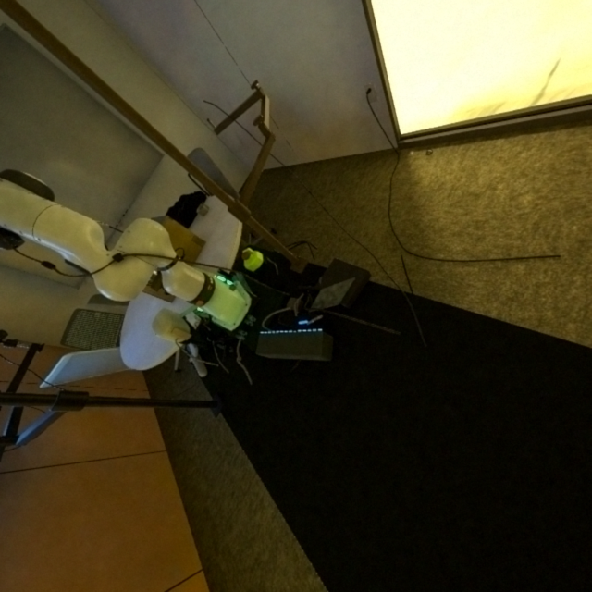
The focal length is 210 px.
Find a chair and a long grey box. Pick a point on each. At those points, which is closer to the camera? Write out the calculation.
Chair: pixel (93, 364), depth ≈ 157.7 cm
Long grey box: pixel (276, 341), depth ≈ 63.3 cm
Comparison: 63.3 < 157.7
Answer: long grey box
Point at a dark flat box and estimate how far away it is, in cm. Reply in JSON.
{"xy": [344, 286], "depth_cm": 60.9}
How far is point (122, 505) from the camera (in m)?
1.39
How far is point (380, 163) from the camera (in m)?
1.81
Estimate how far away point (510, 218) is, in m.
1.11
